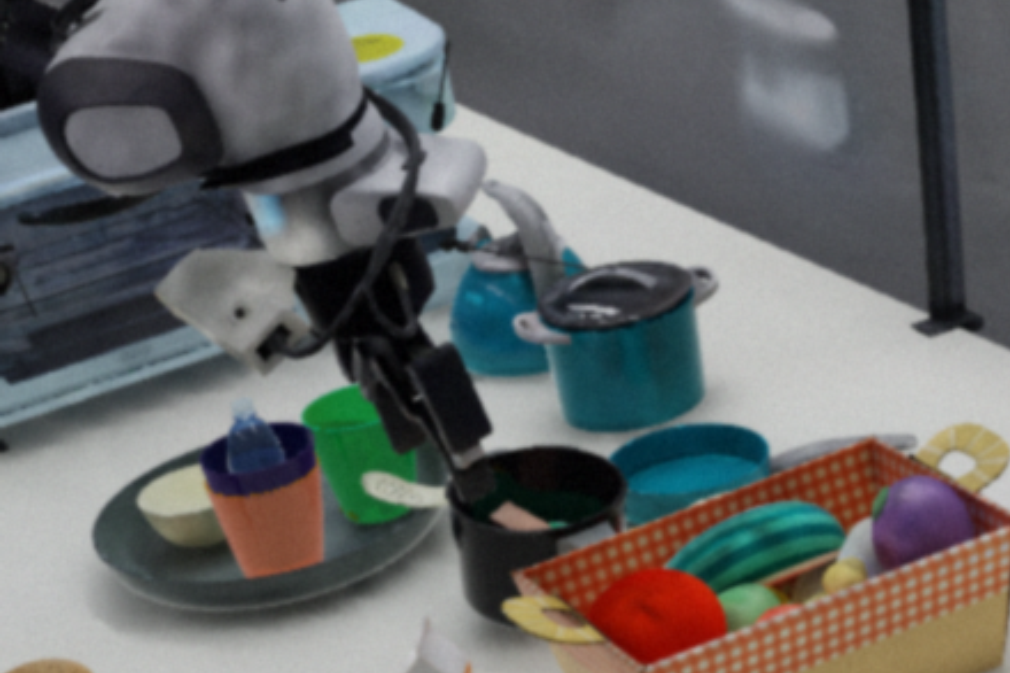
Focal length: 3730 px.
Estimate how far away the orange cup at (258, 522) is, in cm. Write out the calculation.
Actual size ~ 6.8 cm
Opposite edges: (222, 530), (323, 510)
Apparent size = sqrt((323 - 222)**2 + (530 - 510)**2) = 103 px
Distance = focal length * actual size / apparent size = 3730 * 6.8 / 103 = 246.3 cm
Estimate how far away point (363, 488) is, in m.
2.495
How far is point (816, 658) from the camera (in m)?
2.175
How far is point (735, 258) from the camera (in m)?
2.926
